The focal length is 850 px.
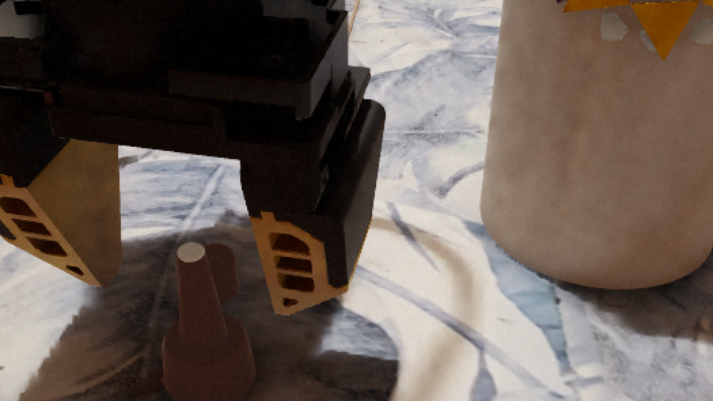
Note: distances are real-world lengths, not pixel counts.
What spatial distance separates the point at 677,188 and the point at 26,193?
21.8 centimetres

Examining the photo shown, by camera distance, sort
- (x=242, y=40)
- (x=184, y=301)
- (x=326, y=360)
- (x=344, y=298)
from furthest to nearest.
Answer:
1. (x=344, y=298)
2. (x=326, y=360)
3. (x=184, y=301)
4. (x=242, y=40)

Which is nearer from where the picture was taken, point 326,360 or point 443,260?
point 326,360

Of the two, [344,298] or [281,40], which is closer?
[281,40]

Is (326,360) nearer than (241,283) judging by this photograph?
Yes

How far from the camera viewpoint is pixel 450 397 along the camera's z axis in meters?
0.29

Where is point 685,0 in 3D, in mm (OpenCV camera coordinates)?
(98, -59, 263)

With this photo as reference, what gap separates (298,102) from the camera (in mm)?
197

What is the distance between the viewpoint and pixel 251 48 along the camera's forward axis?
217 mm

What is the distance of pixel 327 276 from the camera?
0.24 m

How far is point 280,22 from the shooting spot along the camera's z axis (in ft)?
0.72

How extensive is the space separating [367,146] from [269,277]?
0.05 meters

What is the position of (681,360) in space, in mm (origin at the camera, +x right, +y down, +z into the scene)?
(114, 56, 305)

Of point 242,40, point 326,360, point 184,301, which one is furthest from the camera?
point 326,360

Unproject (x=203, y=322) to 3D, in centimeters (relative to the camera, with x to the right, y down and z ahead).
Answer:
(-5.0, 4.0, 27.3)

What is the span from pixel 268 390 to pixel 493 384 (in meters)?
0.08

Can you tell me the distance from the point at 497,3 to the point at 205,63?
39.0cm

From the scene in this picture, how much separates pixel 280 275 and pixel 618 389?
0.414 feet

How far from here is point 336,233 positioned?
221 mm

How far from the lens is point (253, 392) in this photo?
291 mm

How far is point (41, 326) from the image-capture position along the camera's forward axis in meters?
0.32

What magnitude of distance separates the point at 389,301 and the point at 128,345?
0.10 metres

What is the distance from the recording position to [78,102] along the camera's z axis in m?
0.21
